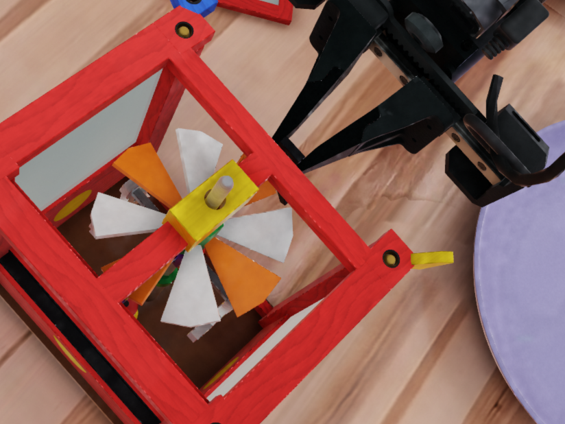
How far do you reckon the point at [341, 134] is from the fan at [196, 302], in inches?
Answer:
4.7
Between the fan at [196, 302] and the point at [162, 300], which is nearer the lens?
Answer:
fan at [196, 302]
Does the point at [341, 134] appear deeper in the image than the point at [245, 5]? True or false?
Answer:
false
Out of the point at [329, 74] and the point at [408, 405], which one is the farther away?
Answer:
point at [408, 405]
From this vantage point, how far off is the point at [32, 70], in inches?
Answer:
19.2
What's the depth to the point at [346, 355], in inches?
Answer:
19.5
